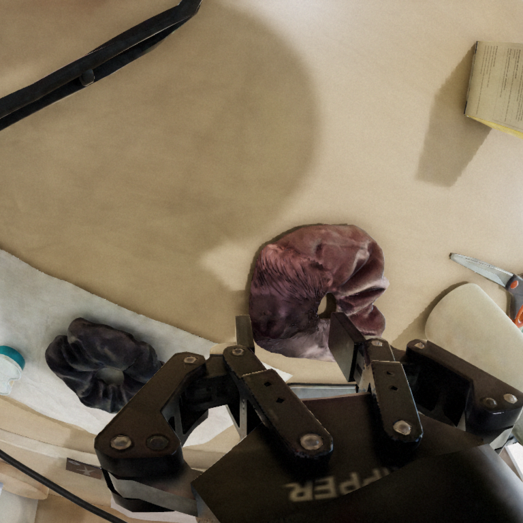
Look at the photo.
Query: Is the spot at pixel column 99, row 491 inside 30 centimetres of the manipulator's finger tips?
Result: no
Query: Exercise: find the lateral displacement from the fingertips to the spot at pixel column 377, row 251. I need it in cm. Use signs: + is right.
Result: +5.3
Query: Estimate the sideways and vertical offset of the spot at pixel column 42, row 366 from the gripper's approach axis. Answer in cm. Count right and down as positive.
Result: [-18.6, +6.0]
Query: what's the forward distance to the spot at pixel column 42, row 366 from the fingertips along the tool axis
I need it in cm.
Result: 4.1
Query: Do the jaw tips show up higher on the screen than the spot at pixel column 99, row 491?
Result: yes
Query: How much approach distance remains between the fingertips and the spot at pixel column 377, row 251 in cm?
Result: 1.1
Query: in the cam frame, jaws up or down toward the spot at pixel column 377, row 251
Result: up
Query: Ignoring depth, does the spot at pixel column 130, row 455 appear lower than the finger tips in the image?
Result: yes
